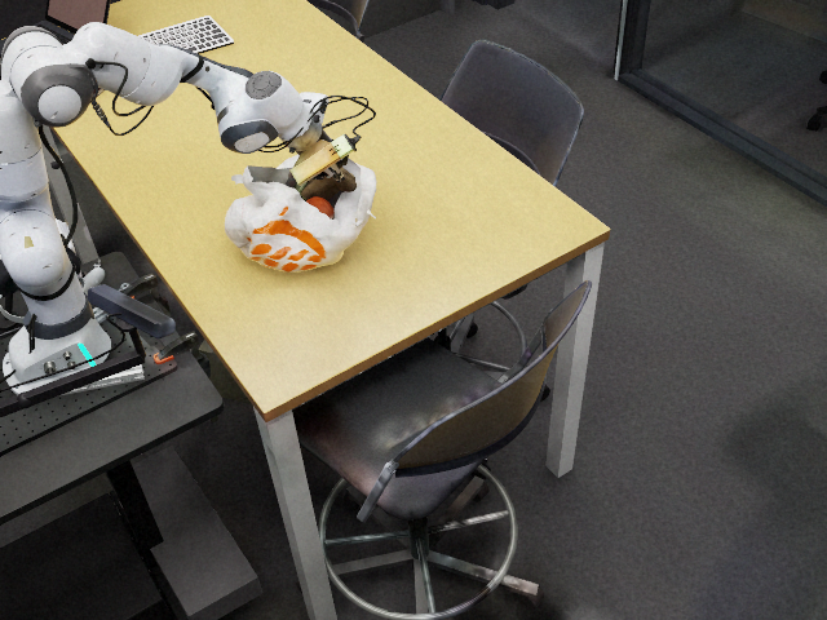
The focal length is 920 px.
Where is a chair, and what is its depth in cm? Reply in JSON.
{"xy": [419, 444], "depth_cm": 167.7}
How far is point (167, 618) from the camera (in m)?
2.592
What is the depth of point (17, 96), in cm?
157.1
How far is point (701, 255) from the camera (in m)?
3.533
